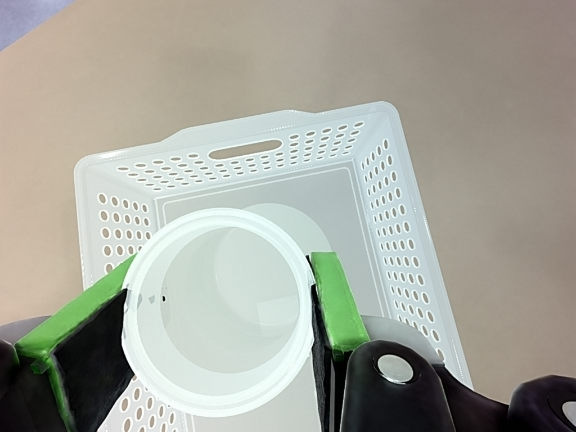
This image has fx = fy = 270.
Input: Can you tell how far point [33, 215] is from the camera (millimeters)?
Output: 242 mm
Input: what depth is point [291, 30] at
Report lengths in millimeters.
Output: 266 mm
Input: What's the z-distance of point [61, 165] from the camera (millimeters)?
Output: 248 mm
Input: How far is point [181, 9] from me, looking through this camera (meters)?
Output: 0.270 m
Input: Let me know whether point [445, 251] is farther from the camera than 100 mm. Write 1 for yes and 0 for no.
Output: 1
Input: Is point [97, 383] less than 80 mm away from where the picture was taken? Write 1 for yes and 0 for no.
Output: 1
